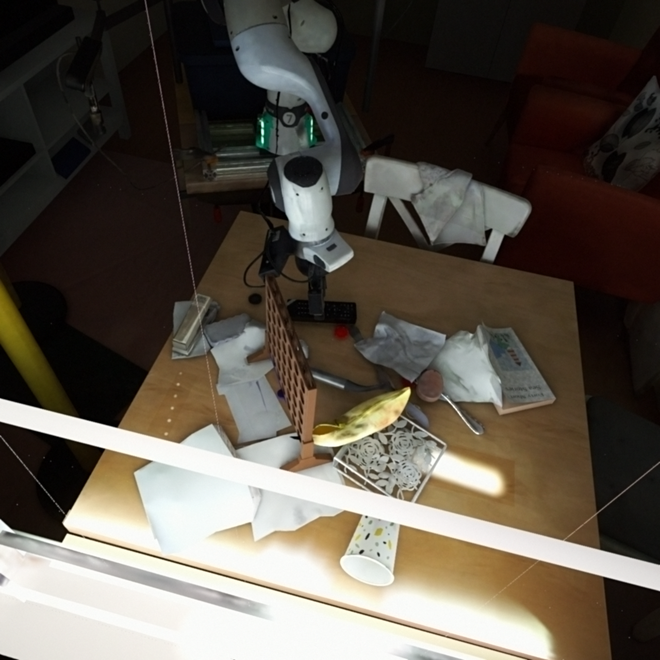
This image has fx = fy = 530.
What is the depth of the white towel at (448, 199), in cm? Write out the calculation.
Physical size ≈ 19.0 cm
Edge pixels: (448, 170), (448, 242)
Apparent size = 242 − 170 = 72 px
Distance from the camera = focal length × physical size ÷ apparent size = 530 × 19.0 ÷ 72 = 139.9 cm
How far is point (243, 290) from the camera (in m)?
1.248
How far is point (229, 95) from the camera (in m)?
1.691
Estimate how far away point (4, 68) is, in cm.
203.3
